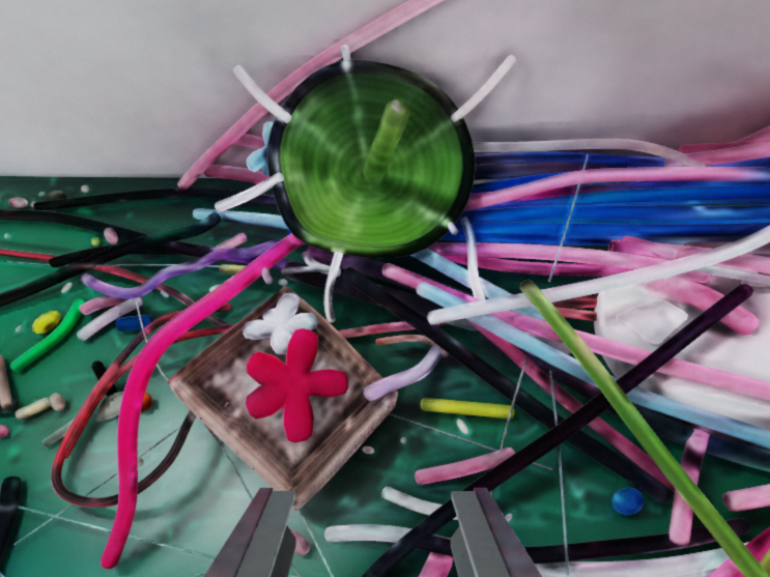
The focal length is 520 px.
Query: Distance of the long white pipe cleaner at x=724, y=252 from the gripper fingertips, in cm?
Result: around 21.0 centimeters
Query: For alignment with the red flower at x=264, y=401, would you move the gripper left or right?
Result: left
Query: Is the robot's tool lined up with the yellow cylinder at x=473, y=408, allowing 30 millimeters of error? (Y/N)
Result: N
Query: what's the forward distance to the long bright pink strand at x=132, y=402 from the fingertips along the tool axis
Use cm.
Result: around 6.2 centimeters
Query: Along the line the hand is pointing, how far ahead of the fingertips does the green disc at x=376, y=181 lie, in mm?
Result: around 155 millimeters
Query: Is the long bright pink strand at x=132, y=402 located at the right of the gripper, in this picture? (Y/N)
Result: N
